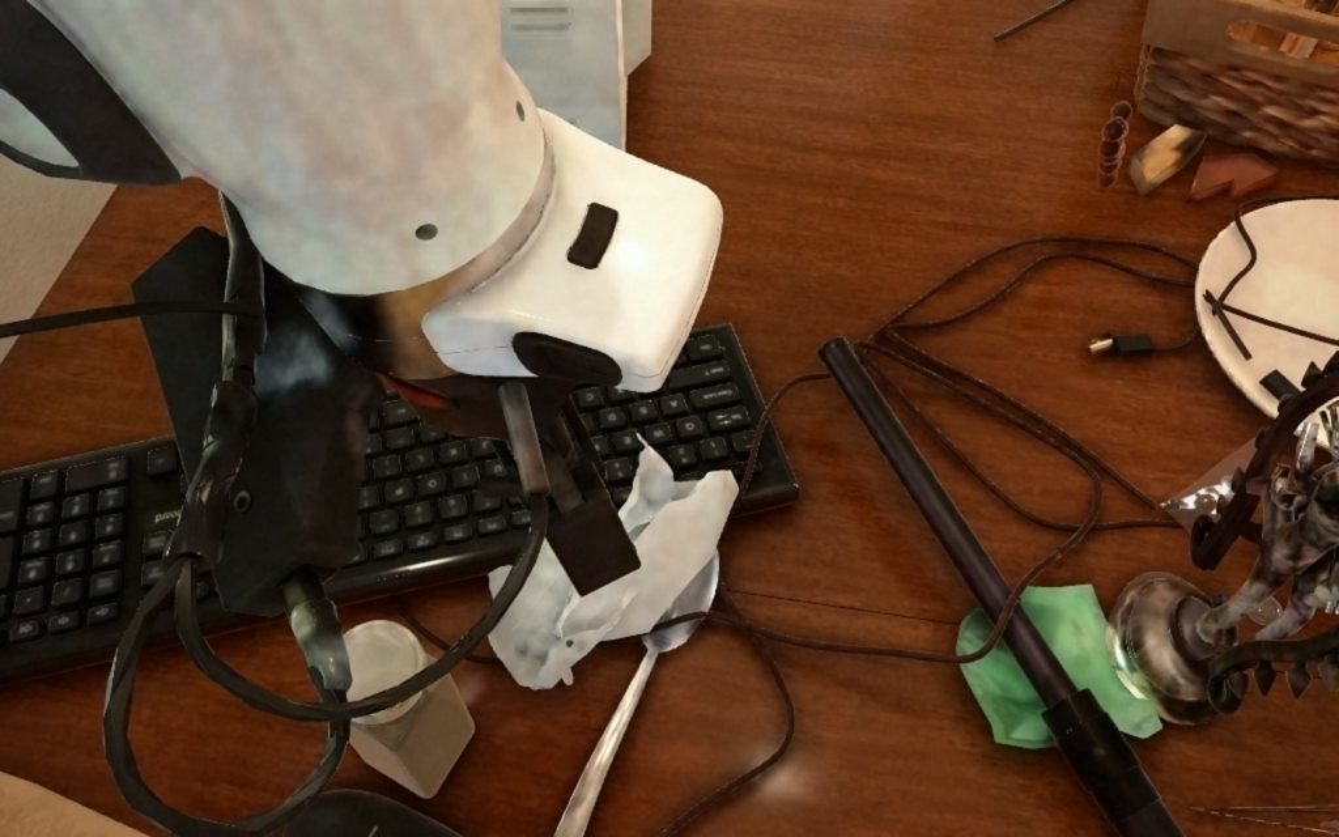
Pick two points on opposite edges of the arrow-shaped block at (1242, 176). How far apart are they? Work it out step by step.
Physical span: about 6.2 cm
Edge pixels: (1195, 179), (1279, 174)
Span in the image = sqrt((1279 - 1195)^2 + (179 - 174)^2) = 84 px
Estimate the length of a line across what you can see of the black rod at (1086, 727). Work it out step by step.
Physical span: about 2.9 cm
Edge pixels: (1057, 747), (1108, 713)
Span in the image = sqrt((1108 - 1057)^2 + (747 - 713)^2) = 61 px
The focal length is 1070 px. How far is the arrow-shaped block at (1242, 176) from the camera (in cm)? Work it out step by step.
Depth = focal length * physical span / span in the image = 1070 * 6.2 / 84 = 79.0 cm
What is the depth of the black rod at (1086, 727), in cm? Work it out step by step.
Depth = focal length * physical span / span in the image = 1070 * 2.9 / 61 = 50.9 cm
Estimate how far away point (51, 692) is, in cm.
56.0
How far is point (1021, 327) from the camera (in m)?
0.700
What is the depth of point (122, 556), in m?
0.580
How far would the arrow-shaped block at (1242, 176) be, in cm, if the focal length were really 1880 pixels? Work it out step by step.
Depth = focal length * physical span / span in the image = 1880 * 6.2 / 84 = 138.8 cm
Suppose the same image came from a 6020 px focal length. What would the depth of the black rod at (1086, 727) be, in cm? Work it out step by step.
Depth = focal length * physical span / span in the image = 6020 * 2.9 / 61 = 286.2 cm
